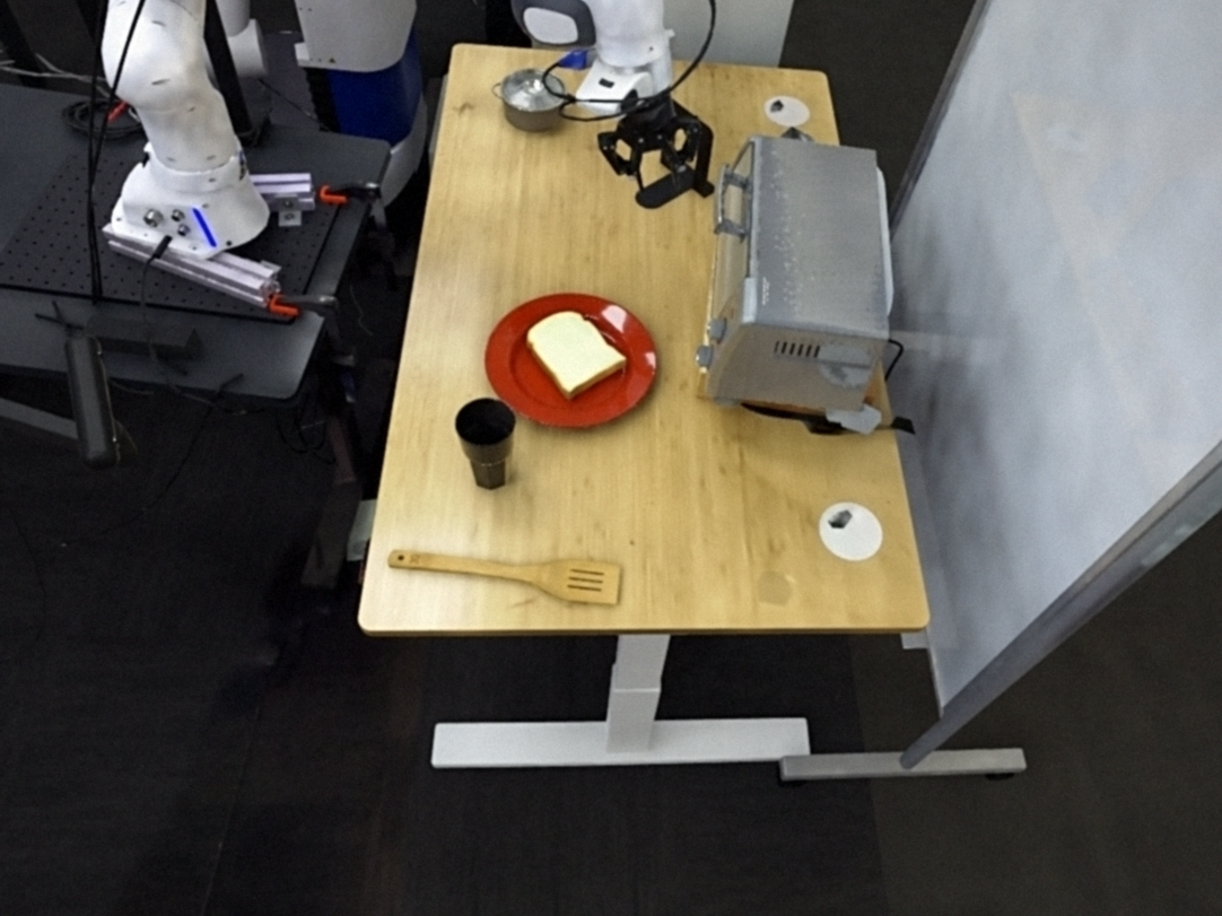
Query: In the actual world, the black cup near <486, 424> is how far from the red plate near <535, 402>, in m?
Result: 0.12 metres
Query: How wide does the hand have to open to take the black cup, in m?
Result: 0.07 metres
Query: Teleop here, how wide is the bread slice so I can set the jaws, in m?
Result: 0.11 metres
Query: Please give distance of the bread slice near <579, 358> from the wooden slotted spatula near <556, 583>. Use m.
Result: 0.36 metres
